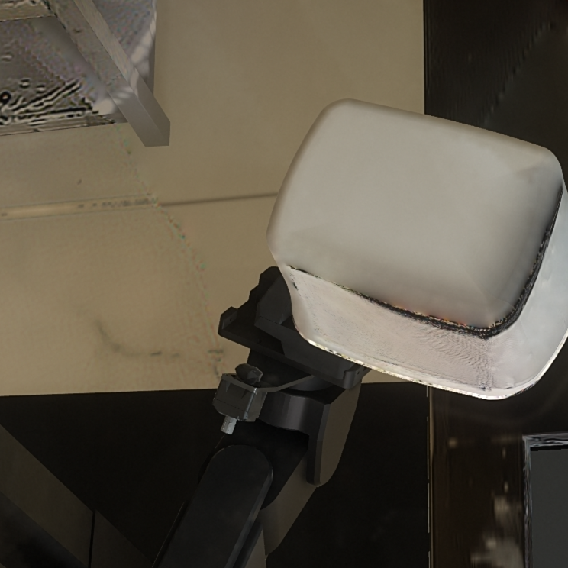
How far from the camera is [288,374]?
60.12 inches

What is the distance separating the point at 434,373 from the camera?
1451mm

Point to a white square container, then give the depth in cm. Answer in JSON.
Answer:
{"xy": [465, 233], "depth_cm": 136.4}

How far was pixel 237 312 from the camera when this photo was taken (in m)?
1.573

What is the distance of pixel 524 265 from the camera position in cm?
135.0

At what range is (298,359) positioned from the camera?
1.531m

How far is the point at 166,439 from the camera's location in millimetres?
2242

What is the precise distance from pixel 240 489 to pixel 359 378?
4.22 inches

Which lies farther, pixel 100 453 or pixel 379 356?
pixel 100 453

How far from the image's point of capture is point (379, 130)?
140.0 cm

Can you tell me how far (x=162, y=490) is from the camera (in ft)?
7.291

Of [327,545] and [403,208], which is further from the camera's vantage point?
[327,545]

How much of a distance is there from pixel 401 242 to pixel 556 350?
14.4 cm

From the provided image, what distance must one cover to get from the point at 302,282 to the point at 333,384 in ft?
0.558

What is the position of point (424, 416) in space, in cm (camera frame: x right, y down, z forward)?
(13.2, 12.4, 218.7)

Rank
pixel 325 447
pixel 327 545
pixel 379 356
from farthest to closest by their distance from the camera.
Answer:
pixel 327 545
pixel 325 447
pixel 379 356

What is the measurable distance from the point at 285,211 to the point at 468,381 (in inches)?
6.33

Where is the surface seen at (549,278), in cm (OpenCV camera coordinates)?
(15.9, -0.3, 139.1)
